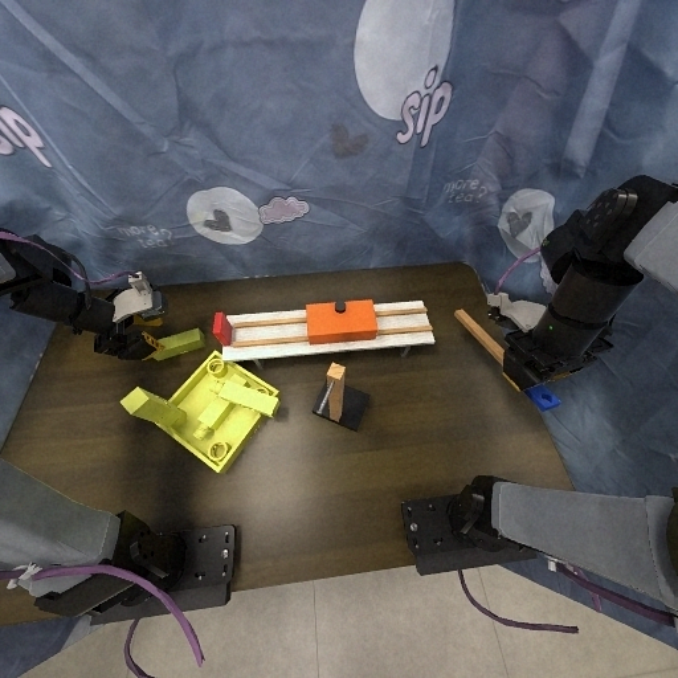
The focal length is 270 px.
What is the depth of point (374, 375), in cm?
56.0
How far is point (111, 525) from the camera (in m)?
0.298
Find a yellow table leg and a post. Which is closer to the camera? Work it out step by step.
Yellow table leg: at (248, 399), depth: about 47.2 cm
Post: at (333, 405), depth: about 40.6 cm
Compare the depths: 40.6 < 47.2
Closer to the camera: post
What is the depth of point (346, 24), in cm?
28.8
